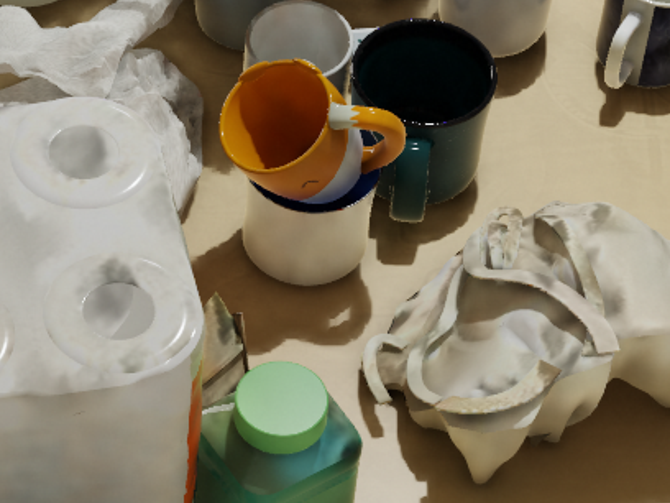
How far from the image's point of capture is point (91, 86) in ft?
7.756

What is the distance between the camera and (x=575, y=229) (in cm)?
219.2

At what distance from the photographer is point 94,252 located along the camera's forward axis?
1.939 metres

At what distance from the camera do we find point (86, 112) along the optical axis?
6.574 feet

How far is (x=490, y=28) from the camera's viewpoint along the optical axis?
2418 mm

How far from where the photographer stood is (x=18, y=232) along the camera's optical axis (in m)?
1.944

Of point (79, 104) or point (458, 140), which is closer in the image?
point (79, 104)

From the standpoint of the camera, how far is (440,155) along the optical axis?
7.596 ft

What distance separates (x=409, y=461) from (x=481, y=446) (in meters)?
0.078

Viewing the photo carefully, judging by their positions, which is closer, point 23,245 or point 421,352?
point 23,245

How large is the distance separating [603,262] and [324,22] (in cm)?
32.2

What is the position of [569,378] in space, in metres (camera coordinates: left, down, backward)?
(-0.152, 0.083, -2.134)

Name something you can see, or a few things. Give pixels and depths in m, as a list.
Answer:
- cream cloth bag (478, 311): 2.212 m
- orange cup (284, 117): 2.281 m

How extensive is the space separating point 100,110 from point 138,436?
8.31 inches

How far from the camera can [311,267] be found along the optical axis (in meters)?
2.291

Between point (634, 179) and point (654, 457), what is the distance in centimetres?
24.5

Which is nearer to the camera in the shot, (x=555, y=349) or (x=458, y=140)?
(x=555, y=349)

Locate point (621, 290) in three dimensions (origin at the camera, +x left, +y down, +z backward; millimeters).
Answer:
(-189, 25, -2163)
